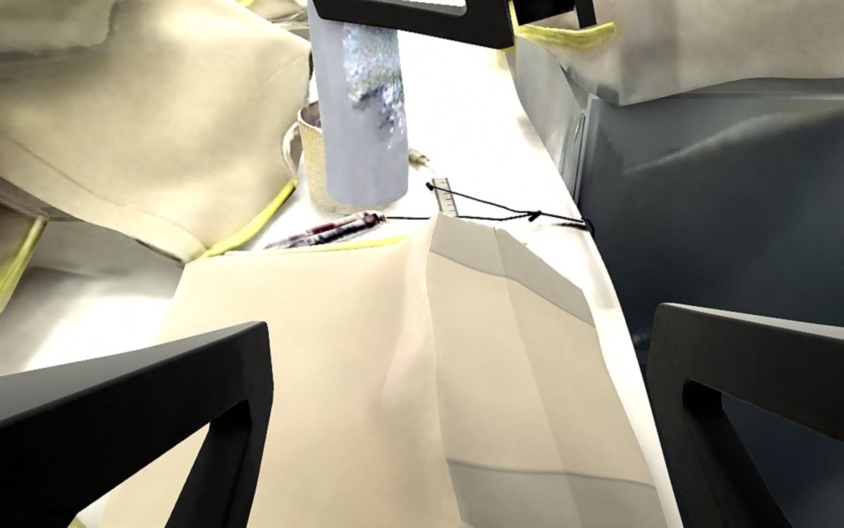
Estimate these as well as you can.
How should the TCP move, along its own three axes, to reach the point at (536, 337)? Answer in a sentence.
In the end effector's own frame, reaching the point at (536, 337) takes a move of 6.4 cm right, 14.3 cm down and 26.5 cm forward.
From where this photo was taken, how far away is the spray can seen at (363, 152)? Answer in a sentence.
The spray can seen at (363, 152) has a depth from the camera of 30.2 cm.
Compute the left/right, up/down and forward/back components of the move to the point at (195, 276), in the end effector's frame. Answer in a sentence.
In the gripper's frame, the offset from the fingertips to the point at (195, 276) is 17.4 cm left, 14.4 cm down and 36.0 cm forward.
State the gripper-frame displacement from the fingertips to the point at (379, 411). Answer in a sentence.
To touch the point at (379, 411), the robot must shift its gripper 2.8 cm left, 14.7 cm down and 19.4 cm forward.
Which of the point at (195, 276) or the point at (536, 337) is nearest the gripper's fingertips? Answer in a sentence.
Given the point at (195, 276) and the point at (536, 337), the closer one to the gripper is the point at (536, 337).
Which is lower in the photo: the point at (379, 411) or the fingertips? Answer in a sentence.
In the photo, the point at (379, 411) appears lower than the fingertips.
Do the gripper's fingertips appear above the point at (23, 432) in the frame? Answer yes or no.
Yes.
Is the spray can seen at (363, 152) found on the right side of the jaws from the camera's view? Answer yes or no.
no
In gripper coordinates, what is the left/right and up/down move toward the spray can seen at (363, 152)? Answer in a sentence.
Aligning the claw with the spray can seen at (363, 152) in the gripper's frame takes 3.2 cm left and 1.3 cm down.
